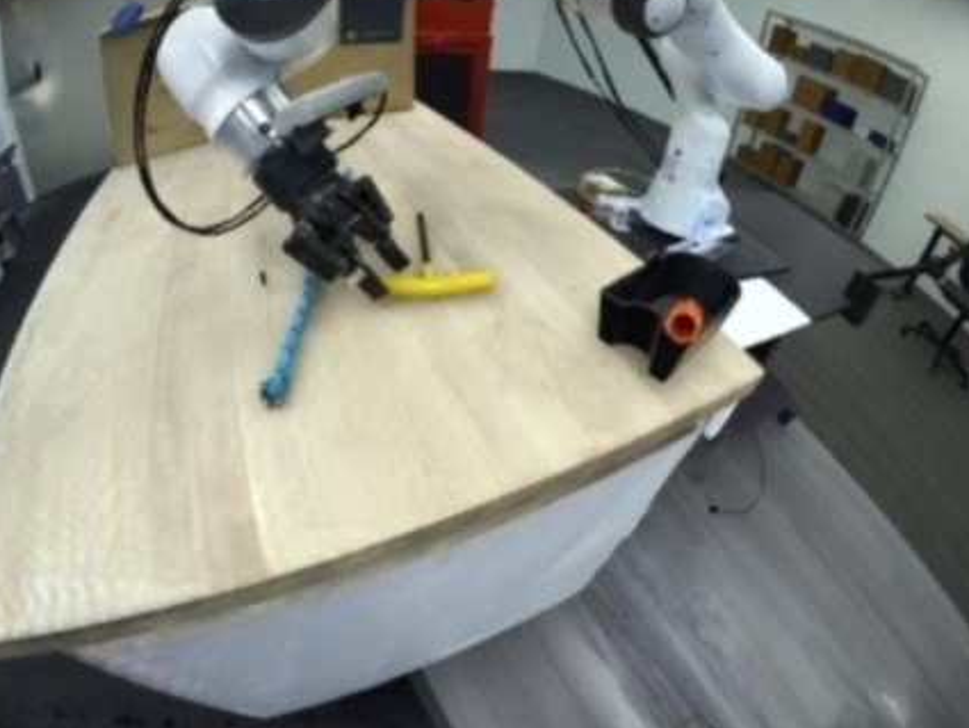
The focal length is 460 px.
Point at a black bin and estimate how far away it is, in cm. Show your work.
Location: (637, 290)
Edge pixels: (631, 271), (704, 344)
Size in the image = sqrt((704 - 631)^2 + (344 - 271)^2) = 103 px
Real size: about 10.1 cm
Distance from the camera = focal length * real size / size in the image = 460 * 10.1 / 103 = 45.1 cm
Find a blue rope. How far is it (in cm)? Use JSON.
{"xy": [279, 382], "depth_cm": 33.8}
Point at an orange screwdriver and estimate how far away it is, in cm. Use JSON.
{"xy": [689, 320], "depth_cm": 36.3}
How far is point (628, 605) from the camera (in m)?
1.06
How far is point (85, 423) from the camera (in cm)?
27.8
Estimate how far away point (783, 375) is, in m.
1.82
